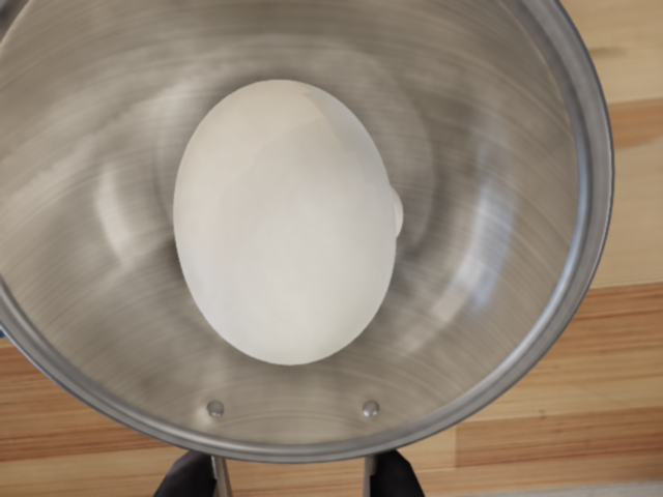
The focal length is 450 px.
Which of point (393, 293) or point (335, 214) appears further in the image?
point (393, 293)

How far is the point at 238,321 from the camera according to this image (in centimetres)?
6.5

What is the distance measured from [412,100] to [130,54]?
50mm

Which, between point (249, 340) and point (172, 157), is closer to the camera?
point (249, 340)

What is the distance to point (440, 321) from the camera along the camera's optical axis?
0.098m

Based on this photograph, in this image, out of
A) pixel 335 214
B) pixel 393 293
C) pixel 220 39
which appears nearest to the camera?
pixel 335 214

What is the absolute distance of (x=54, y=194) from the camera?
81 millimetres

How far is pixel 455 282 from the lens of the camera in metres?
0.097

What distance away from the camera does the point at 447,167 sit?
9.0 cm

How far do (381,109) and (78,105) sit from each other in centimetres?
5.3

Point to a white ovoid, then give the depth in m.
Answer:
(248, 194), 0.058 m

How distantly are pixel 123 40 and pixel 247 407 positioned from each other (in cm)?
7.4

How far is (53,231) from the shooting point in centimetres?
8.2

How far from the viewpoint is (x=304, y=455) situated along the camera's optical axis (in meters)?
0.093

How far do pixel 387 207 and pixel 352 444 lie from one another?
0.056 metres

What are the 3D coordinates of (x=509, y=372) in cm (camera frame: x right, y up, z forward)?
(3.2, -2.2, 8.2)

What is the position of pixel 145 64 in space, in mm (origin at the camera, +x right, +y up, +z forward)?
(-32, 32, 78)

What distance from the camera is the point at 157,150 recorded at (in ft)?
0.293
